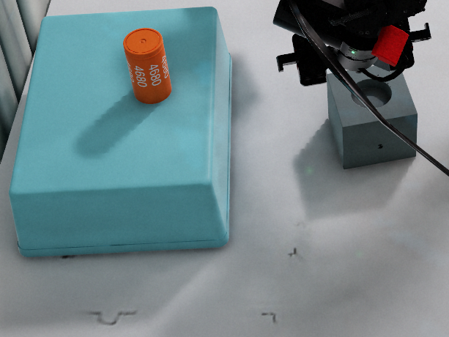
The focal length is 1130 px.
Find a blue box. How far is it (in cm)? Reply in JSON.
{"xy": [161, 162], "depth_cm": 129.5}
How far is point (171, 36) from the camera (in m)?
1.439
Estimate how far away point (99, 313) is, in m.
1.286
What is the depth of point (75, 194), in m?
1.276
